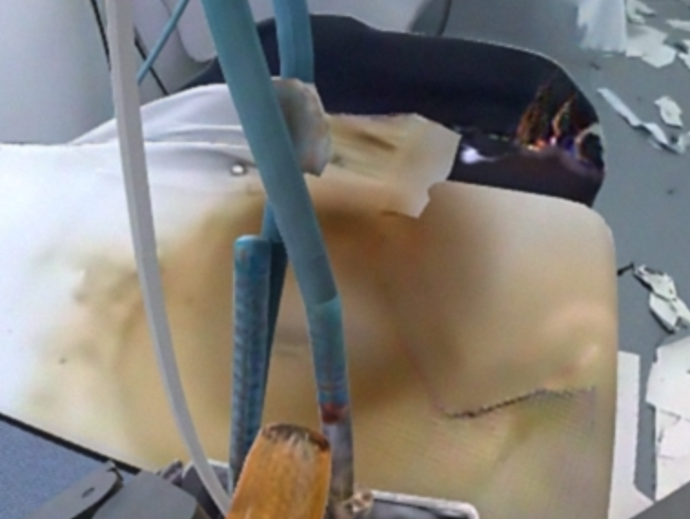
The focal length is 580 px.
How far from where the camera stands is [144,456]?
27.6 centimetres

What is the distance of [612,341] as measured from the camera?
316 millimetres

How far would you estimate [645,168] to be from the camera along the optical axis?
59.98 inches

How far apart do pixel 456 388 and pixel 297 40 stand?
0.703ft

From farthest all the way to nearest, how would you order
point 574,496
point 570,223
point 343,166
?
1. point 343,166
2. point 570,223
3. point 574,496

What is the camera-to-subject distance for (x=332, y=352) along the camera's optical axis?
0.163 metres

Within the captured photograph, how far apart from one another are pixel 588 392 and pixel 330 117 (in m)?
0.264

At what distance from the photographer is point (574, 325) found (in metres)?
0.322

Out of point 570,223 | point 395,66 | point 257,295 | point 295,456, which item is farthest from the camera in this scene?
point 395,66

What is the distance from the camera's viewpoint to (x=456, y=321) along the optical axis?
1.072 ft

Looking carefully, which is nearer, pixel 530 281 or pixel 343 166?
pixel 530 281

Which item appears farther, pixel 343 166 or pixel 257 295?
pixel 343 166

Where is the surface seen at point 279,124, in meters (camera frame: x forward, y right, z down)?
(0.130, -0.015, -0.031)

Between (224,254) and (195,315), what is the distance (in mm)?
49

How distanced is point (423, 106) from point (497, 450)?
278 mm

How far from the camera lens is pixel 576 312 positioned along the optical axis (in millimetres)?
328

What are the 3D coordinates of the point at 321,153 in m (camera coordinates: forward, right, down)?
(0.143, -0.006, -0.026)

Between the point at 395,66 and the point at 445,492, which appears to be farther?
the point at 395,66

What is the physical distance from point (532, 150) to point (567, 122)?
0.037 metres

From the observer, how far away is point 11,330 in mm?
328

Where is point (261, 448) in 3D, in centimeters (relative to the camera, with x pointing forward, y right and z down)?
(13.8, -2.0, 4.7)

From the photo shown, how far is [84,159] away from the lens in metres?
0.435

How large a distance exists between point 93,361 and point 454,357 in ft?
0.673
